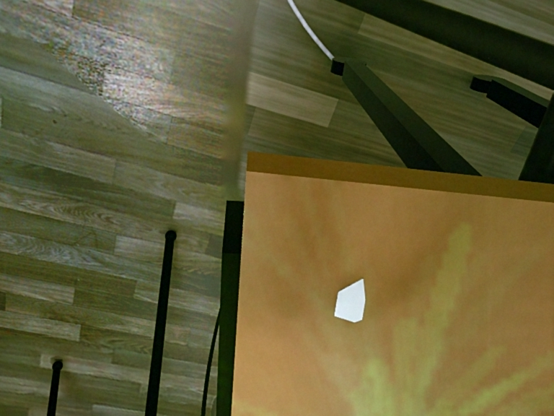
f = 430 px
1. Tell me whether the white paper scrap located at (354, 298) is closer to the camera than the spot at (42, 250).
Yes
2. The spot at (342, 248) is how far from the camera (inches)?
7in
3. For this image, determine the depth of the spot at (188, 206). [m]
1.05m
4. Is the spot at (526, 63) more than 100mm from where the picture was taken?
Yes
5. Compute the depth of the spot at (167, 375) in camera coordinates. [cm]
134cm
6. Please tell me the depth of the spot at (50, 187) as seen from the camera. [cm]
100cm
